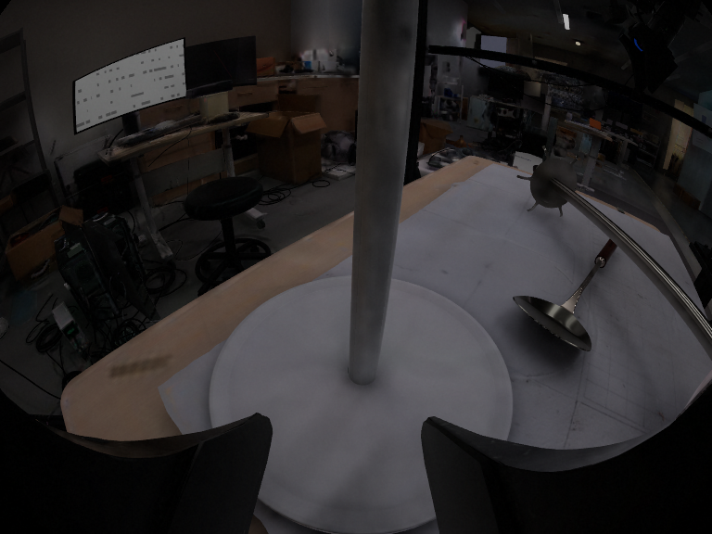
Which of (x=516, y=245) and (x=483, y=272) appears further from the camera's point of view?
(x=516, y=245)

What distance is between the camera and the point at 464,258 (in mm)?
322

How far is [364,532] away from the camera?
0.350 feet

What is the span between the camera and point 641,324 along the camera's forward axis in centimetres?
22.7

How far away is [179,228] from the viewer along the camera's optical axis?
1.674 meters

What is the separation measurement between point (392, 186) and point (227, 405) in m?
0.161

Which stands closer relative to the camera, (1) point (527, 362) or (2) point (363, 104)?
(2) point (363, 104)

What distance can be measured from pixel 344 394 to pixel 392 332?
0.063 meters

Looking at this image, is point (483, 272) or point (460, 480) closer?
point (460, 480)

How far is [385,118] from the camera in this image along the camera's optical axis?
0.090 m

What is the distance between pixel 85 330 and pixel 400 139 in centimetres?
154.6

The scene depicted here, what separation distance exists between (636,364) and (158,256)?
1849 millimetres

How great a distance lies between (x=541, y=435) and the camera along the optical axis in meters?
0.154

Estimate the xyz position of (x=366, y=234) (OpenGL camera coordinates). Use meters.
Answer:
(0.004, 0.013, -0.118)

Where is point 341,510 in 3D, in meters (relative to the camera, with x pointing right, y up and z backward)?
(-0.007, -0.124, -0.118)

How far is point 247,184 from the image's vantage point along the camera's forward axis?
1.043m

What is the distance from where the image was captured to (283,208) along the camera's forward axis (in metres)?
1.883
